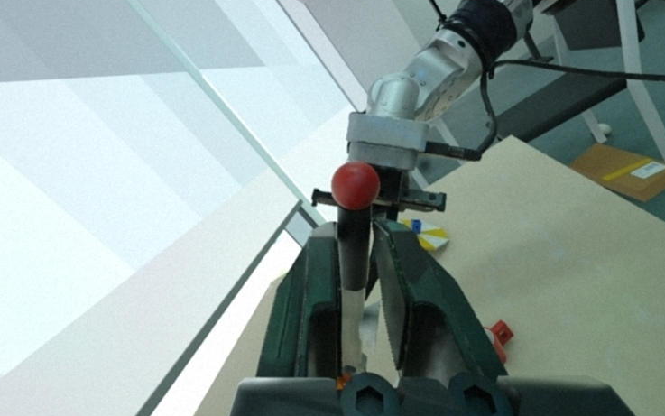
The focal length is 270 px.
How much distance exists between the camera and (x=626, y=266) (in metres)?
0.249

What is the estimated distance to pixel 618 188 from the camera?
120.1cm

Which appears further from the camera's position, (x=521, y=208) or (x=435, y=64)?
(x=521, y=208)

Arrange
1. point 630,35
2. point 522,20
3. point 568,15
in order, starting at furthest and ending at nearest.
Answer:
point 568,15, point 630,35, point 522,20

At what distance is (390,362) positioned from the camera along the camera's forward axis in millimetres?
336

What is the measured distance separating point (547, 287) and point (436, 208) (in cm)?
18.1

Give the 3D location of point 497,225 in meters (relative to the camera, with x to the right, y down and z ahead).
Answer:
(0.248, 0.026, 0.403)

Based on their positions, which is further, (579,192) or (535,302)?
(579,192)

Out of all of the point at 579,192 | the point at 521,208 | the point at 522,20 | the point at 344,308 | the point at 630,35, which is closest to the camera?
the point at 344,308

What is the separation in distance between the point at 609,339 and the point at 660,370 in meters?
0.031

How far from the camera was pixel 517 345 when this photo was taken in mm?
257

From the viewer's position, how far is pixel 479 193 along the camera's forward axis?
1.638 feet

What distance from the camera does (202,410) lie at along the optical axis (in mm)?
542

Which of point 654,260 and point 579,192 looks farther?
point 579,192

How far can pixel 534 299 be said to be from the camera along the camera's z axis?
0.920ft

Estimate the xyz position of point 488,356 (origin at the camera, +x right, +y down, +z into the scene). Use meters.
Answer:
(0.029, 0.027, 0.049)

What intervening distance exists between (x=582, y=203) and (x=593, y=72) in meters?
0.150

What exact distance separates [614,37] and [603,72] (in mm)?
1239

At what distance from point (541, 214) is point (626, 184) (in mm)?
1257

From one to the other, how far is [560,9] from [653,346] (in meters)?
0.280

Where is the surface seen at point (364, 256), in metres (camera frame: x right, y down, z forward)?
(0.012, 0.019, 0.103)

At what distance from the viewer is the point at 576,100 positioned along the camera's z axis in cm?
113.5

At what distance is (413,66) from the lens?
25.6cm
